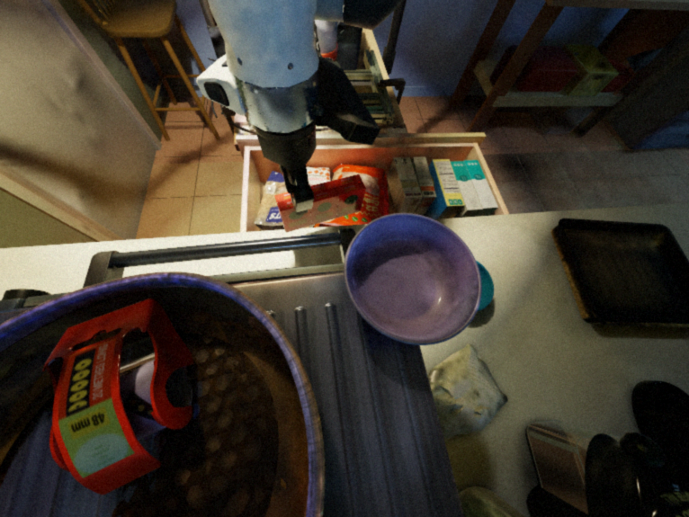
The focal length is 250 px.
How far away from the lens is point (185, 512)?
0.17 metres

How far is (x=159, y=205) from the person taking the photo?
1.58 m

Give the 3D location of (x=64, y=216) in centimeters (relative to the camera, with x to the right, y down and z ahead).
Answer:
(-117.6, -17.8, 103.3)

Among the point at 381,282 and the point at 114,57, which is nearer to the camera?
the point at 381,282

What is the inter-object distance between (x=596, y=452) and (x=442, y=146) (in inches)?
30.85

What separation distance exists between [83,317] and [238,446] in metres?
0.15

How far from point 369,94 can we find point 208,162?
1.35 meters

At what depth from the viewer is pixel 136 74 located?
56.17 inches

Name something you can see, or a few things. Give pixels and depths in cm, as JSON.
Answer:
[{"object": "red tape holder", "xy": [96, 436], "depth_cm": 13.1}, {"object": "light purple bowl", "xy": [432, 278], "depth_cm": 24.6}, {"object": "black tray", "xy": [651, 262], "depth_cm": 58.7}, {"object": "wooden stool", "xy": [115, 25], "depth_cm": 123.5}]

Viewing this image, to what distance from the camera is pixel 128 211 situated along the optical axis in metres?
1.44

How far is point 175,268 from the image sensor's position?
49.2 cm

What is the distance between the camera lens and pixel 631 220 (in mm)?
638

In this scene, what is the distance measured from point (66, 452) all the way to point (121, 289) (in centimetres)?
9.4

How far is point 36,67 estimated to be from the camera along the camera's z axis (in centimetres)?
99.7

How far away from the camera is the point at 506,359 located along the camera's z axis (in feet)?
1.55

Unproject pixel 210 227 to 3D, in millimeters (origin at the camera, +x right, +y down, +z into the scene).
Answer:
(-840, -193, 1550)

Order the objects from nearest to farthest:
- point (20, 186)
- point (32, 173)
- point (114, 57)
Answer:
point (20, 186) < point (32, 173) < point (114, 57)

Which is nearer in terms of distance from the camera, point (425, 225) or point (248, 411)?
point (248, 411)
